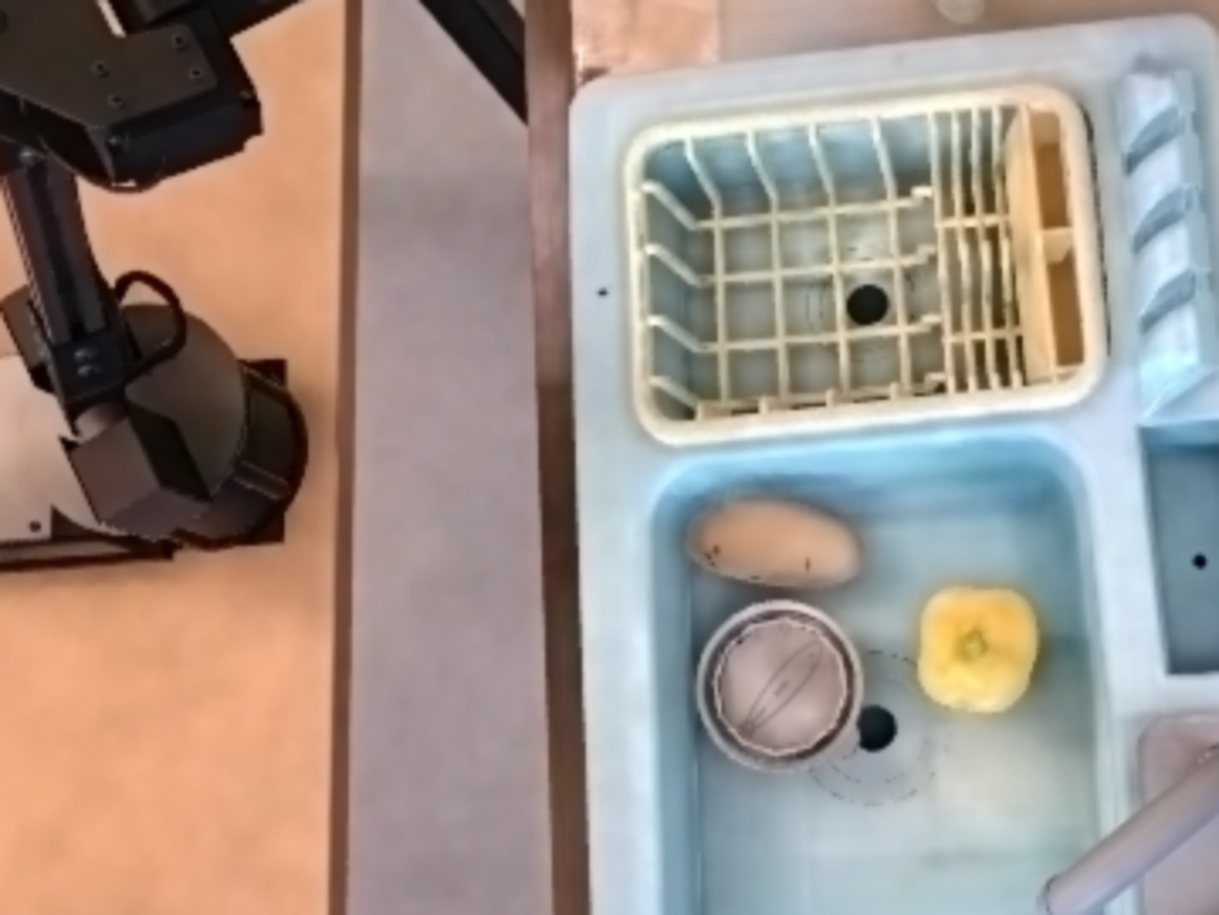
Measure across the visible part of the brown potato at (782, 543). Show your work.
Real span ~ 7.1 cm
Edges: (691, 521), (862, 564)
Apparent span = sqrt((862 - 691)**2 + (564 - 521)**2) = 176 px
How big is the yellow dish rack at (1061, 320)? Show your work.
Real span ~ 18.3 cm
Edges: (630, 289), (1096, 240)
Apparent span = sqrt((1096 - 630)**2 + (289 - 240)**2) = 469 px
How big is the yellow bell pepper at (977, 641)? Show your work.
Real span ~ 4.5 cm
Edges: (972, 711), (982, 590)
Apparent span = sqrt((982 - 972)**2 + (711 - 590)**2) = 121 px
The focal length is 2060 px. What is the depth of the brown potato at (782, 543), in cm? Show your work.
Depth = focal length * real span / apparent span = 2060 * 7.1 / 176 = 83.1 cm
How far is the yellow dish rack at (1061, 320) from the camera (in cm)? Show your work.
Depth = focal length * real span / apparent span = 2060 * 18.3 / 469 = 80.4 cm
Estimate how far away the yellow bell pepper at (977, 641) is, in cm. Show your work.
Depth = focal length * real span / apparent span = 2060 * 4.5 / 121 = 76.6 cm
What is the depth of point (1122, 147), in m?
0.793
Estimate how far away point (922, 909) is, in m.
0.800
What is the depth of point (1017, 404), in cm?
77.4
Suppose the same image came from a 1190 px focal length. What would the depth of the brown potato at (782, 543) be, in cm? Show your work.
Depth = focal length * real span / apparent span = 1190 * 7.1 / 176 = 48.0 cm
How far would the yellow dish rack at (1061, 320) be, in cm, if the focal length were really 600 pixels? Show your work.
Depth = focal length * real span / apparent span = 600 * 18.3 / 469 = 23.4 cm
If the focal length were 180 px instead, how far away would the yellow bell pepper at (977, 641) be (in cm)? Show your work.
Depth = focal length * real span / apparent span = 180 * 4.5 / 121 = 6.7 cm
